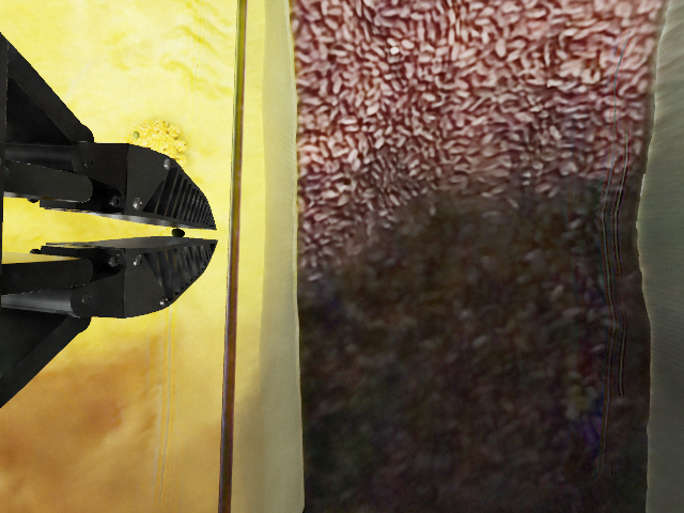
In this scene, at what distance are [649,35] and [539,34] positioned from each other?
3.10 inches

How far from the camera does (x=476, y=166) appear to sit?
352mm

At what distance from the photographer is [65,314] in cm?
10.3

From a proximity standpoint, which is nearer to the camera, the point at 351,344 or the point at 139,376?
the point at 139,376

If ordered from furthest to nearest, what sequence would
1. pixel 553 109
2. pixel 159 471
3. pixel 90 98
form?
pixel 553 109 > pixel 90 98 > pixel 159 471

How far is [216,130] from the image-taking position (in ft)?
0.946

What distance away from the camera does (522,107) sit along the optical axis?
1.100 ft

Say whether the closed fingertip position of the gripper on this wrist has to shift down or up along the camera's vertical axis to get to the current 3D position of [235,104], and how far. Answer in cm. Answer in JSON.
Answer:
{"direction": "up", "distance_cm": 7.4}

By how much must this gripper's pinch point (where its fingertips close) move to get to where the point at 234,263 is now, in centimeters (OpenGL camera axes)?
(1.5, -1.5, -2.3)

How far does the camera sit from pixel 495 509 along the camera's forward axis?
0.339 m

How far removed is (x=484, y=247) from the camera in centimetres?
34.5

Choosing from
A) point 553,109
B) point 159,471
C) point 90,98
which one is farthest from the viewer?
point 553,109

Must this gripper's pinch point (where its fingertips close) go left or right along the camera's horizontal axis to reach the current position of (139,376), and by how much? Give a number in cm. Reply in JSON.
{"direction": "left", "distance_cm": 7.4}

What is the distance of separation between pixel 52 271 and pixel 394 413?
30.9cm

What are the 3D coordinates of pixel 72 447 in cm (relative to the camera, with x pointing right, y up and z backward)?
(-19.7, -13.9, -28.1)

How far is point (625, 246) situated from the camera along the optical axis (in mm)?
325

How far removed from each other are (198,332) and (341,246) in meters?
0.138

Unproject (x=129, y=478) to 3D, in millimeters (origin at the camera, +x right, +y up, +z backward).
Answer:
(-150, -157, -273)

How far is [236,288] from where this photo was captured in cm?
20.3

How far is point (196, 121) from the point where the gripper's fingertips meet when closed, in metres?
0.157

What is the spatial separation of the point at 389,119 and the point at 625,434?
1.108 feet

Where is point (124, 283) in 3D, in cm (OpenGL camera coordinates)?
(-6.8, -0.8, -12.0)

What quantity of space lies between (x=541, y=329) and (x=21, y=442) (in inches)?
16.14

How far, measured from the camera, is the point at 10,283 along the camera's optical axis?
0.082 m

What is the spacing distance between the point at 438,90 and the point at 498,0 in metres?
0.083

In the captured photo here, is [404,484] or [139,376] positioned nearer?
[139,376]
